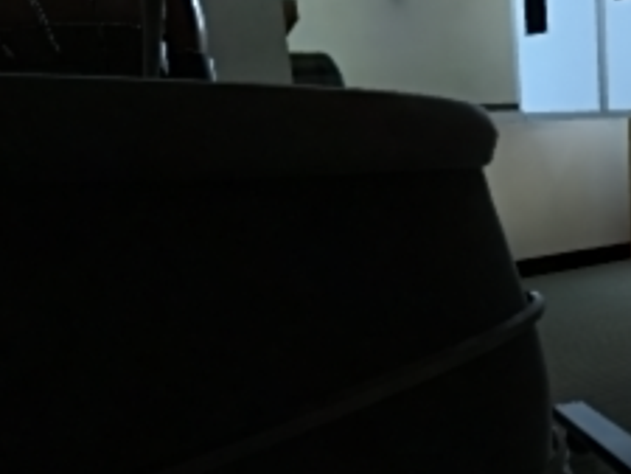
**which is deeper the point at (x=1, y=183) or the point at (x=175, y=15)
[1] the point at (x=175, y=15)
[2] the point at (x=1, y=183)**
1

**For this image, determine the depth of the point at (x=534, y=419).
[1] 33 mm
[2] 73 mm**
2

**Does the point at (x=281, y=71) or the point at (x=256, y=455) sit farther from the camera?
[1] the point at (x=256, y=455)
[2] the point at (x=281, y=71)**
2

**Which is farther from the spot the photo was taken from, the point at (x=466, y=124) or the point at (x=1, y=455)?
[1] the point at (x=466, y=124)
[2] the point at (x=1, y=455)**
1

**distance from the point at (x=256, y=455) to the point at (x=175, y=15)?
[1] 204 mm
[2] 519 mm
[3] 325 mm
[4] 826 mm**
2

